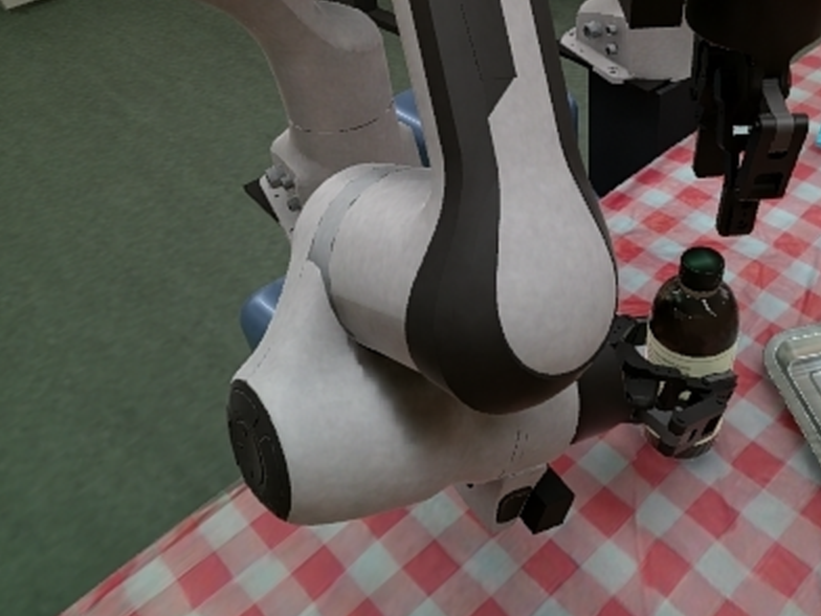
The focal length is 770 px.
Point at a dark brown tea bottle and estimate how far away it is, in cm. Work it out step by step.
Position in the image: (704, 340)
Edge pixels: (649, 321), (738, 333)
Apparent size = sqrt((738 - 649)^2 + (333 - 321)^2) = 90 px
Real size: about 6.1 cm
Depth = focal length * real size / apparent size = 770 * 6.1 / 90 = 52.2 cm
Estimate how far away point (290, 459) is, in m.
0.336
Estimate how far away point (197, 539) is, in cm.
59.2
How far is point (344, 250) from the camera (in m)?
0.349
